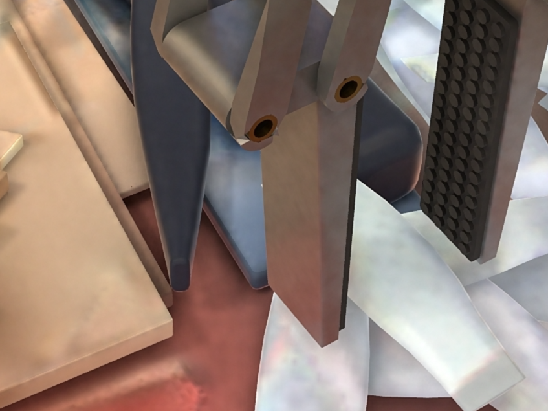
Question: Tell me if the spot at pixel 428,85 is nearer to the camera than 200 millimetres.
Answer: No

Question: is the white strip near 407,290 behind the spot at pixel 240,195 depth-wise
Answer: No

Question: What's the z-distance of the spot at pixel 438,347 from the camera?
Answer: 383 millimetres

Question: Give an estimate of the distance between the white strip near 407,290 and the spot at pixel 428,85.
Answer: 85 millimetres

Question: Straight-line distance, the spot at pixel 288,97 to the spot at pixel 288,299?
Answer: 88 millimetres

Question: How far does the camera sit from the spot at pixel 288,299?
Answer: 385 millimetres

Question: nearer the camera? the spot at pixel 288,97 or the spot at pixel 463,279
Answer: The spot at pixel 288,97

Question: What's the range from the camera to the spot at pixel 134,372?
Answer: 424 millimetres

